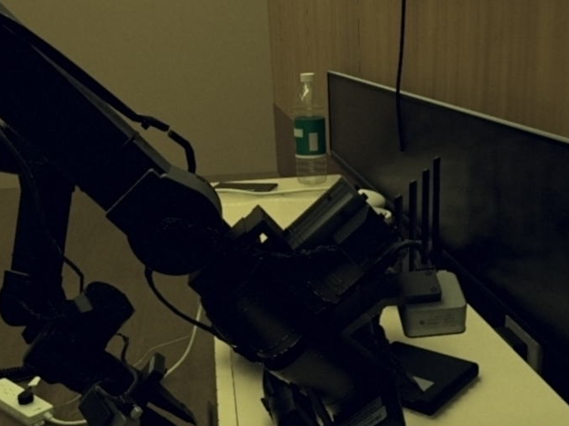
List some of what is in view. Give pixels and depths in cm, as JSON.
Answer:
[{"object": "white power strip", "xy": [35, 416], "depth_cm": 144.0}, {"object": "clear water bottle", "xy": [309, 102], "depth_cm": 149.8}]

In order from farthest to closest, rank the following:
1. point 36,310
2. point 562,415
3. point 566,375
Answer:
point 36,310, point 566,375, point 562,415

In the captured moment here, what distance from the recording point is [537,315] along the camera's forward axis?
0.733 metres

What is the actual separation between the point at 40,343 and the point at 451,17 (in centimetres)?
71.9

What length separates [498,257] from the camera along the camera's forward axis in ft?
2.735

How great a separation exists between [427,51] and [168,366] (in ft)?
3.187

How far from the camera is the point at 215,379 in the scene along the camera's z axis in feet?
5.224

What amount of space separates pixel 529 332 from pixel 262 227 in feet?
1.474

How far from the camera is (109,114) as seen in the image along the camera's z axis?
0.418 metres

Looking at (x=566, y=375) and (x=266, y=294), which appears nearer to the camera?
(x=266, y=294)

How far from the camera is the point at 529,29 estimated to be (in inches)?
30.92

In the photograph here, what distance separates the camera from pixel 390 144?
4.344 feet

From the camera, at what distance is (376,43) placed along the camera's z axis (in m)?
1.496

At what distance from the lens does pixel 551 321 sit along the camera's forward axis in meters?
0.701

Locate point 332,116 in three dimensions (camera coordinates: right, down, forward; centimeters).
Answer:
(13.5, -26.1, 192.4)

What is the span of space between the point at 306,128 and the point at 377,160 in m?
0.178

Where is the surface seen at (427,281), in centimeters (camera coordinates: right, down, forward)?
(9.7, 4.6, 45.7)

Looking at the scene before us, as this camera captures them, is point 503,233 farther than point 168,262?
Yes
